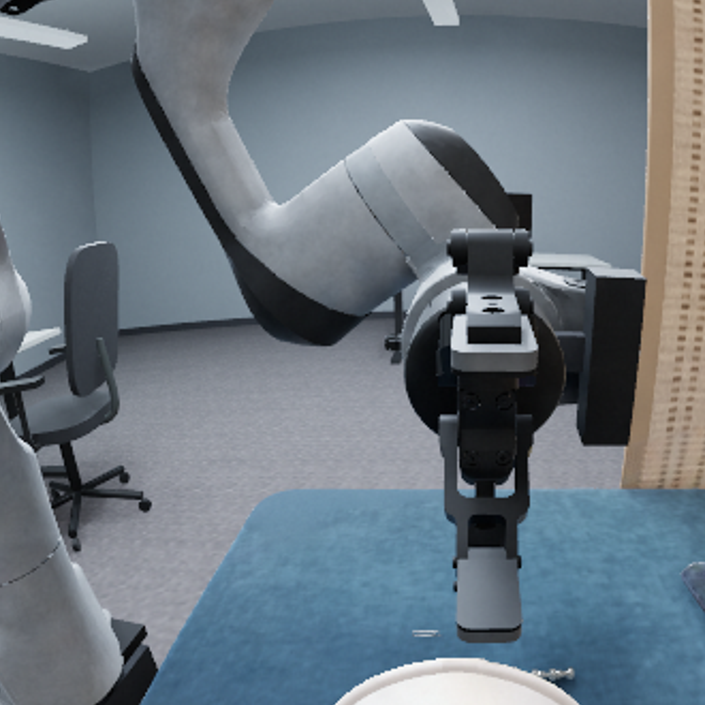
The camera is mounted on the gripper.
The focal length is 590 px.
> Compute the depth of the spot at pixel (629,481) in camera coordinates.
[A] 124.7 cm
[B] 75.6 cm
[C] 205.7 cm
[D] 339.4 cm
B
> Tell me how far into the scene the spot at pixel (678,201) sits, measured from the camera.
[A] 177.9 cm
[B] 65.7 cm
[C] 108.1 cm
B
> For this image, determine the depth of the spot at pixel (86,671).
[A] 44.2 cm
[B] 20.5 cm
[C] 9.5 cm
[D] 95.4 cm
A
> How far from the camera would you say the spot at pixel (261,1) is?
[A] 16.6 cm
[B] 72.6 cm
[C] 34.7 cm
C
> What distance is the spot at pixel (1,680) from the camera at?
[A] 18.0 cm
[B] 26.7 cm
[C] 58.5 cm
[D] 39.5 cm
D
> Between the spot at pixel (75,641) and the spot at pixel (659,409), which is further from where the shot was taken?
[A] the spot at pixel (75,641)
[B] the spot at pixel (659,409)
B
